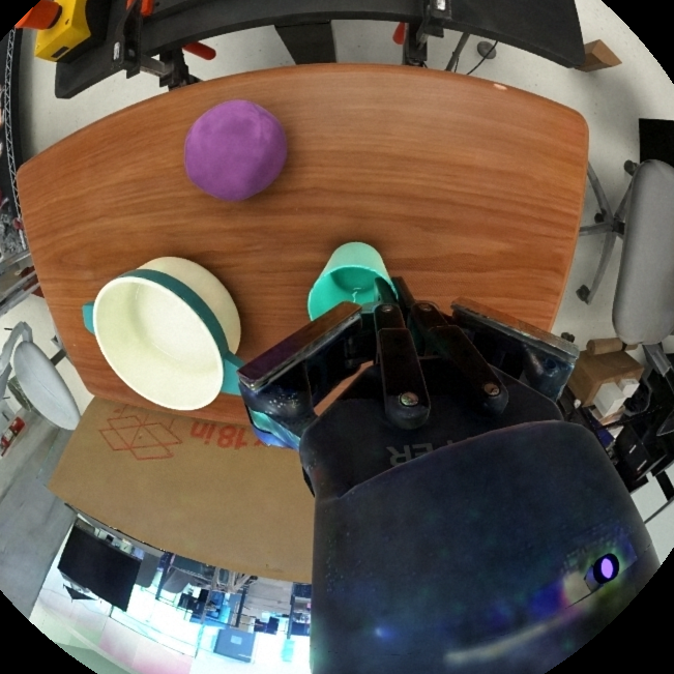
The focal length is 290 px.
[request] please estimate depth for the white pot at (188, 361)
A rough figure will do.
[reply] About 27 cm.
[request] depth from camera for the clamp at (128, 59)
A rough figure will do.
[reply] About 12 cm.
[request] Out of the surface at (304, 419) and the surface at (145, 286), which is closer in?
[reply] The surface at (304, 419).
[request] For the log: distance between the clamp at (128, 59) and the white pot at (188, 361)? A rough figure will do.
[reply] About 30 cm.
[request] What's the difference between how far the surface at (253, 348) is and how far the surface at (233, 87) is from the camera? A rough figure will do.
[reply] About 12 cm.
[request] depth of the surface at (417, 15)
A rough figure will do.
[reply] About 12 cm.
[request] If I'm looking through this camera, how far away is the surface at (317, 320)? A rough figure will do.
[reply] About 11 cm.
